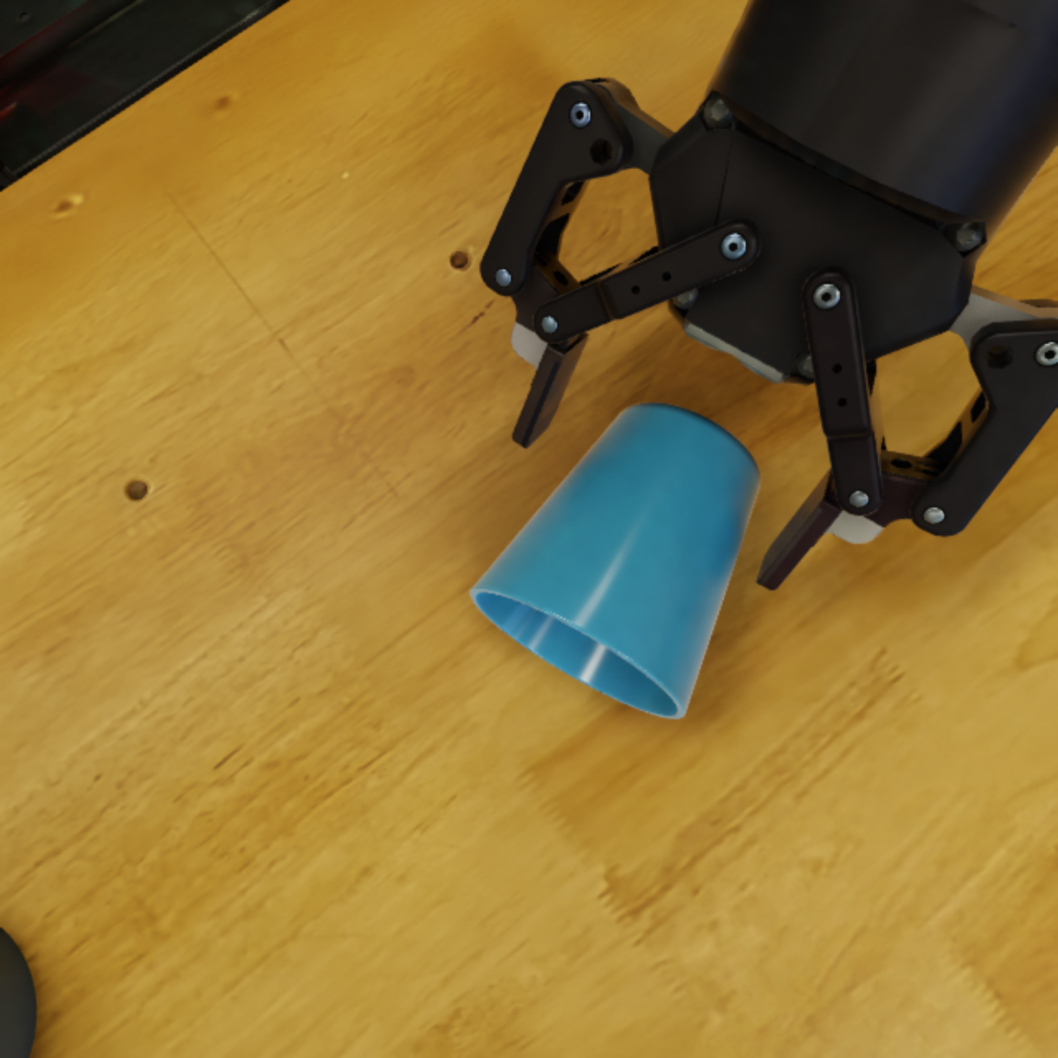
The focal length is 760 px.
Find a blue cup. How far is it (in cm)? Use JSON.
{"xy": [650, 594], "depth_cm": 21.5}
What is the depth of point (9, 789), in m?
0.280
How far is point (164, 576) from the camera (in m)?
0.294
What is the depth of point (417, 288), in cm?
31.4
